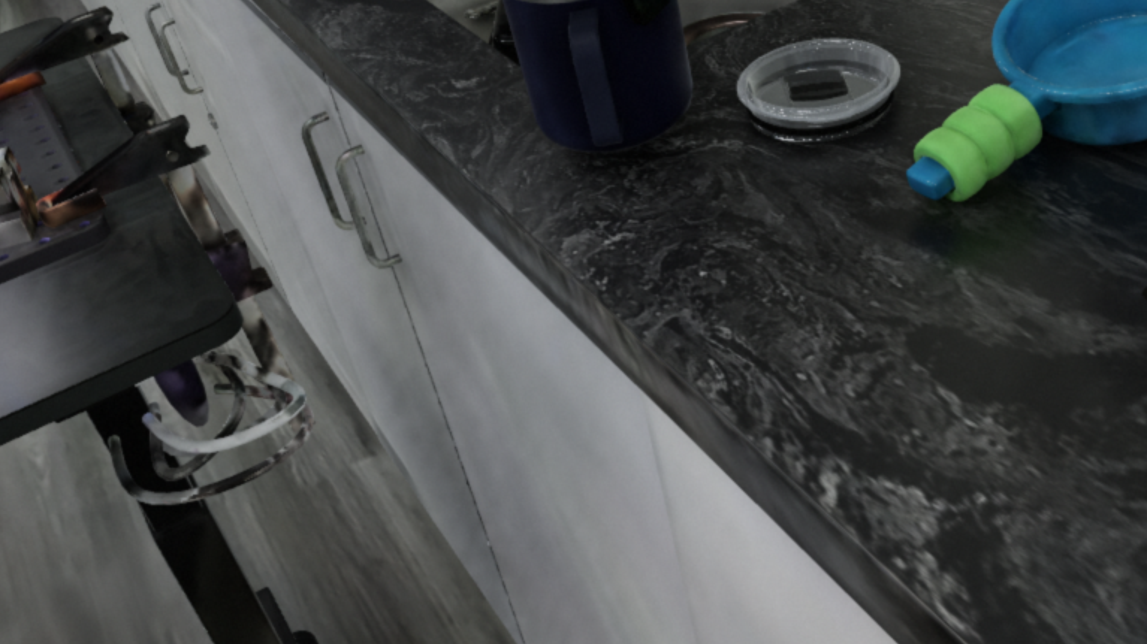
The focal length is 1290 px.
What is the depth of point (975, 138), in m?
0.606
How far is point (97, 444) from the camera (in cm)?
205.2
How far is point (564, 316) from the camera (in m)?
0.701
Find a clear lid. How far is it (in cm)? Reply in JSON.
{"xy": [799, 91], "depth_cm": 72.2}
